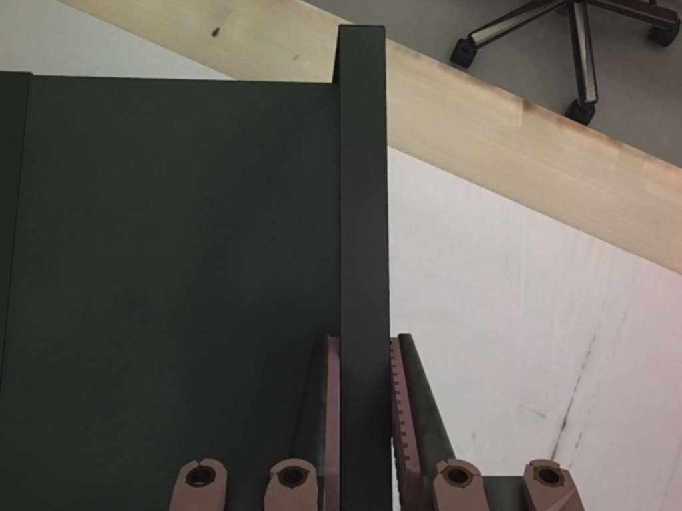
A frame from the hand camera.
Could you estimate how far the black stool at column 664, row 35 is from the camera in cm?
119.0 centimeters or so.
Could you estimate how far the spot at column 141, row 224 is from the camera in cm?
20.8 centimeters or so.
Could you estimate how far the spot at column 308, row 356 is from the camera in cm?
20.3 centimeters or so.
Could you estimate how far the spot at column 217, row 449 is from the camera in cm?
19.7 centimeters or so.
